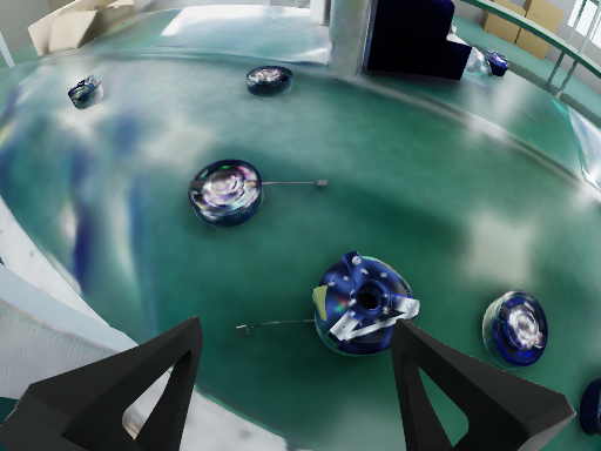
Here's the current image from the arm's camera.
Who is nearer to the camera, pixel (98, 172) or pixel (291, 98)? Pixel (98, 172).
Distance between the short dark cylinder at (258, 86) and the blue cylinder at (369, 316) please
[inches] Around 12.0 inches.
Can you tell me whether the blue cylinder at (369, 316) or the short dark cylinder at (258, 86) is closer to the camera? The blue cylinder.
